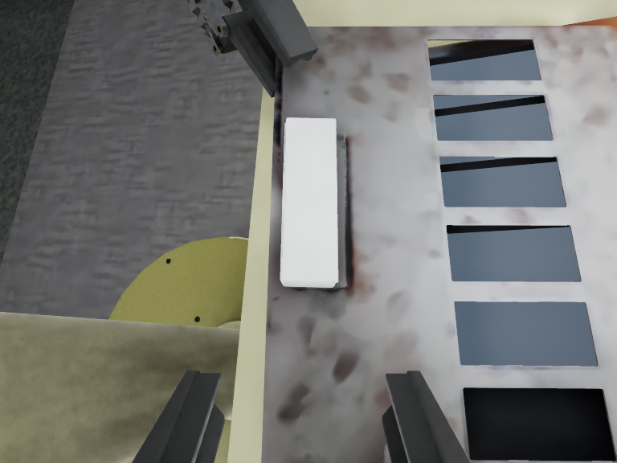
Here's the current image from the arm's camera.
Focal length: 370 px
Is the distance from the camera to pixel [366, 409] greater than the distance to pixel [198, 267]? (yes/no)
No
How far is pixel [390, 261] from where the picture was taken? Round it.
About 9 inches
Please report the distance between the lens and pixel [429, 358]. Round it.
About 8 inches
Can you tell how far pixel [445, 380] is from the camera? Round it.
About 8 inches
